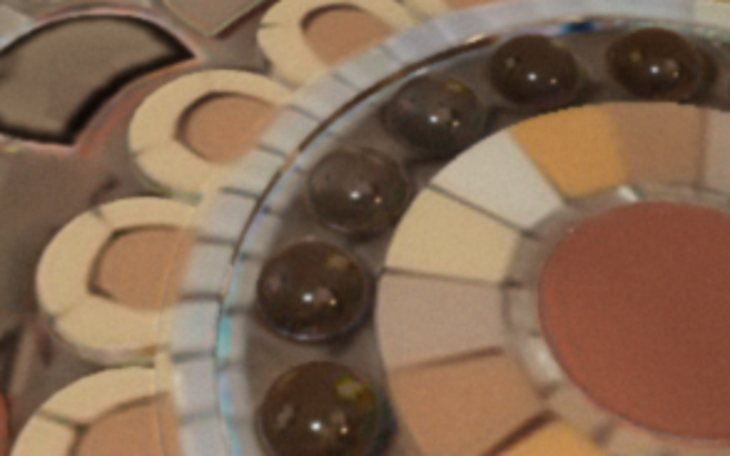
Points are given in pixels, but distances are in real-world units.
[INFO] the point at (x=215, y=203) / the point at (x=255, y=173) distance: 1 centimeter.
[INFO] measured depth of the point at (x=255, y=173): 21 centimeters.
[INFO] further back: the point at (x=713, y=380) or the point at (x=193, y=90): The point at (x=193, y=90).
